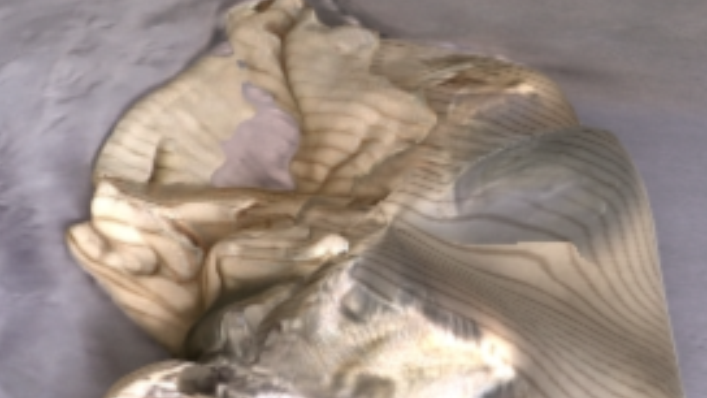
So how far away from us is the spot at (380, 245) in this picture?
From the viewpoint of this photo, the spot at (380, 245) is 4.7 feet away.

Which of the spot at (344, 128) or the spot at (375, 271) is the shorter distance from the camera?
Looking at the spot at (344, 128) and the spot at (375, 271), what sits nearer the lens is the spot at (375, 271).

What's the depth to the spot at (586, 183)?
Relative to the camera, the spot at (586, 183) sits at a depth of 5.1 feet.

